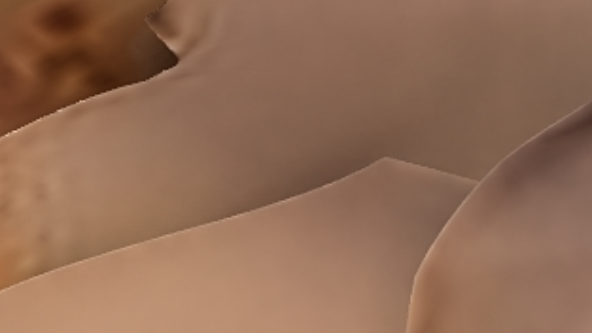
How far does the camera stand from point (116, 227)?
235 mm

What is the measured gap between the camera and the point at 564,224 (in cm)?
18.5

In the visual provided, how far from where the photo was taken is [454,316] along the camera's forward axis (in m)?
0.177

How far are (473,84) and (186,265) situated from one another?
2.80 inches

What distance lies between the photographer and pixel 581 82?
264mm

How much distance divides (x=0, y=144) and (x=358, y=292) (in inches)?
2.73

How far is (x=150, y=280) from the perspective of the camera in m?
0.216

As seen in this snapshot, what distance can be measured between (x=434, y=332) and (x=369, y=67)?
0.096 meters

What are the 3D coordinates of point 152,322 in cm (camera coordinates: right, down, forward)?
(-2.1, 2.3, 21.1)

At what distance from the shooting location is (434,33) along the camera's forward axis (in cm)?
27.1

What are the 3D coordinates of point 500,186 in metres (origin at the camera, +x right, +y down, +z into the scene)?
(0.026, 0.003, 0.190)

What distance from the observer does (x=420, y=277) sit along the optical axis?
0.182 metres

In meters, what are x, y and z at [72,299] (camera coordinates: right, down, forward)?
(-0.033, 0.020, 0.214)

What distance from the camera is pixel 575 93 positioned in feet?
0.860

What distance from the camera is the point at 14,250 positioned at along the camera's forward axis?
9.08 inches
